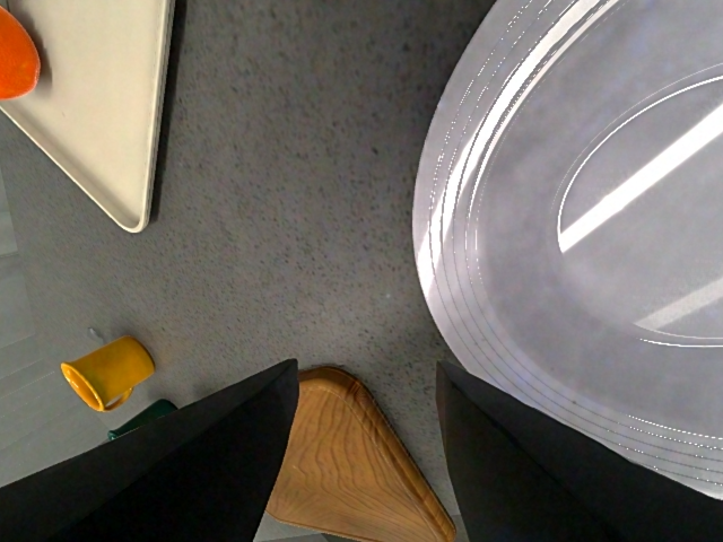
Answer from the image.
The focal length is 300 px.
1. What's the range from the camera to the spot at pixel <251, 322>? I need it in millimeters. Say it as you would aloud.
two hundred ninety-four millimetres
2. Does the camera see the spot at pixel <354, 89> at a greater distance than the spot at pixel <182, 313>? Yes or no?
no
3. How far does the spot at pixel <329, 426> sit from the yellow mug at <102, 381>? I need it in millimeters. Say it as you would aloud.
three hundred twenty-eight millimetres
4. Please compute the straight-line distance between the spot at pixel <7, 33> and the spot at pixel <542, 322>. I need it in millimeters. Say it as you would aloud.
four hundred twenty-five millimetres
